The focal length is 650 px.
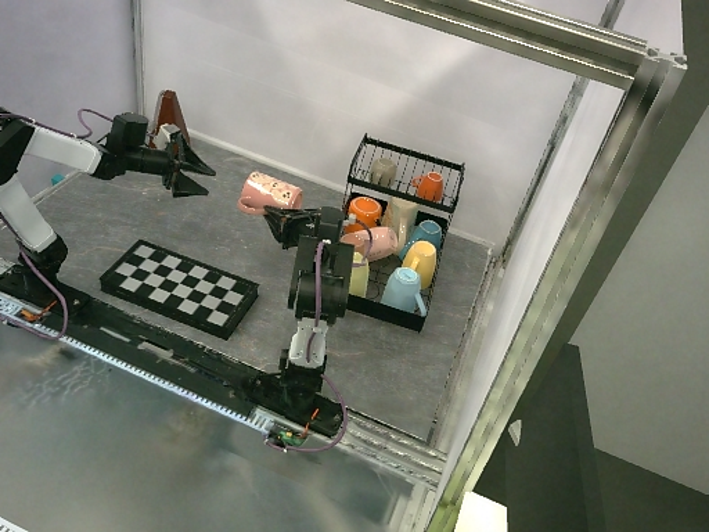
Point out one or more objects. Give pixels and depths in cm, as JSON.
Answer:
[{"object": "black dish rack", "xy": [360, 308], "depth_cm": 149.9}, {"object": "light blue cup", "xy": [400, 283], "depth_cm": 145.1}]

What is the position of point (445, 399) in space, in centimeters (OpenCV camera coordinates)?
(20.0, 29.5, 143.3)

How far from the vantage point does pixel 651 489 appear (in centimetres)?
223.8

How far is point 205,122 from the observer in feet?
6.548

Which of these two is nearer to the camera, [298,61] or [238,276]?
[238,276]

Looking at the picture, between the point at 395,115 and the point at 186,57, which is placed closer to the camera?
the point at 395,115

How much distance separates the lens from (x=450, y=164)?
65.44 inches

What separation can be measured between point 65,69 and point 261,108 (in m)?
0.523

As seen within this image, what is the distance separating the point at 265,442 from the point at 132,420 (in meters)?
0.254

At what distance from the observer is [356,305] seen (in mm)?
1497

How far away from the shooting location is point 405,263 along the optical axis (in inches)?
62.48

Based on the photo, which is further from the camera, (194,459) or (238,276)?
(238,276)

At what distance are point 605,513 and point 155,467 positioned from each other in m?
1.600

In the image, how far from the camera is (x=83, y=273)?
4.873 ft

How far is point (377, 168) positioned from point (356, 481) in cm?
74.0

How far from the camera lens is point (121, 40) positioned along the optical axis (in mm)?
1825

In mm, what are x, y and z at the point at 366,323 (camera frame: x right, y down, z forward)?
(28, 135, 1525)

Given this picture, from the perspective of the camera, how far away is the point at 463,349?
1556 millimetres
